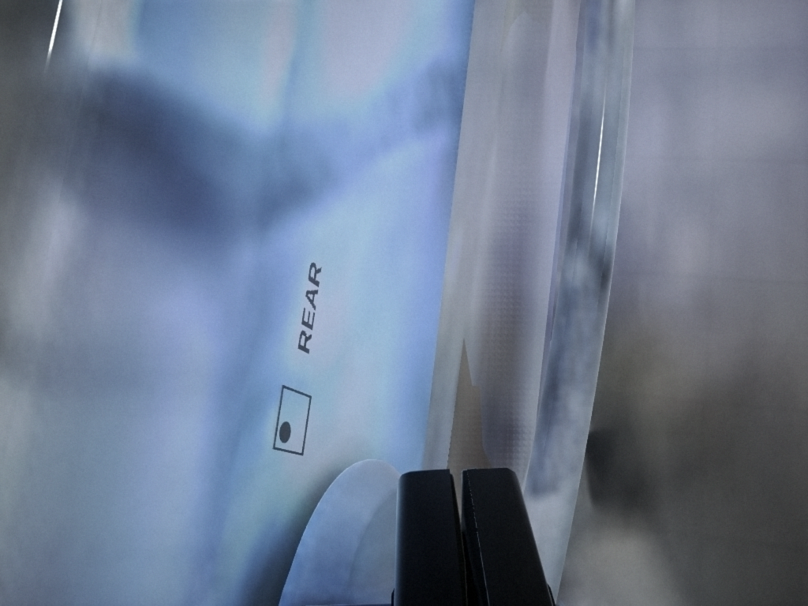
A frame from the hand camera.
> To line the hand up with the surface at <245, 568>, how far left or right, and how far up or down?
Correction is 2.9 cm to the left and 1.3 cm down.
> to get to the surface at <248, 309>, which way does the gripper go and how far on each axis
That's 2.8 cm to the left, 2.4 cm up and 2.1 cm forward.
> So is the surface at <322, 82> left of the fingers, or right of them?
The answer is left.
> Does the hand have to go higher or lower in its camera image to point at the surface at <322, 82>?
Move up in the image.
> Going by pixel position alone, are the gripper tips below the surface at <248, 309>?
Yes.
